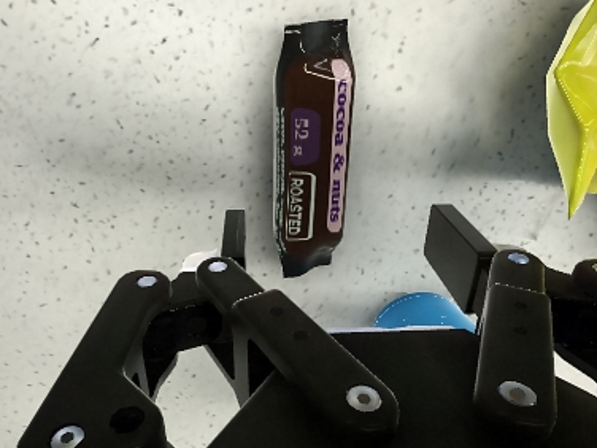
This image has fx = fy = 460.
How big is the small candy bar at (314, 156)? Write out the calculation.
True span ≈ 12.4 cm
Endpoints: (314, 22), (314, 268)
Span in the image = 268 - 22 = 246 px
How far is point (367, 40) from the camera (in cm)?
21.7
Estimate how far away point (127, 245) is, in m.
0.266
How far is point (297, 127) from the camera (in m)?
0.214
